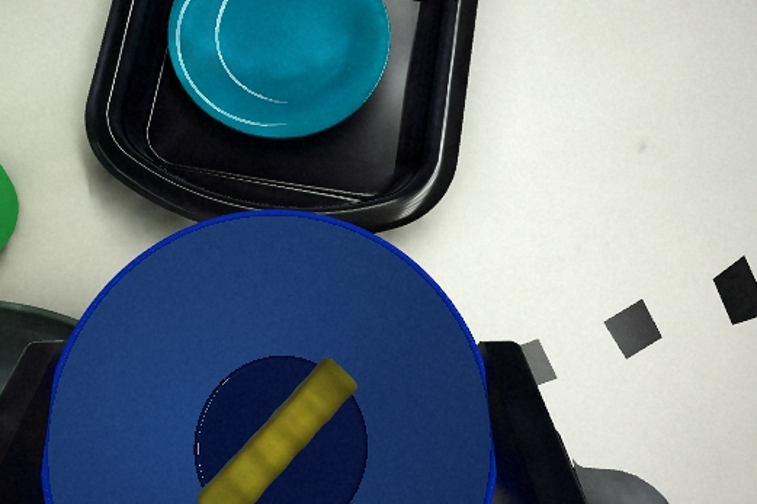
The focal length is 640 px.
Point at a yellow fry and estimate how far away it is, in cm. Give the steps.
Pixel: (324, 389)
Opposite edges: (261, 427), (294, 457)
Apparent size = √((294 − 261)² + (457 − 427)²) = 45 px
Physical size ≈ 1.1 cm
Distance = focal length × physical size / apparent size = 640 × 1.1 / 45 = 15.6 cm
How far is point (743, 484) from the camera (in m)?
0.264
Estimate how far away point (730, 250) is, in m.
0.283
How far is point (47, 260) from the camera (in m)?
0.278
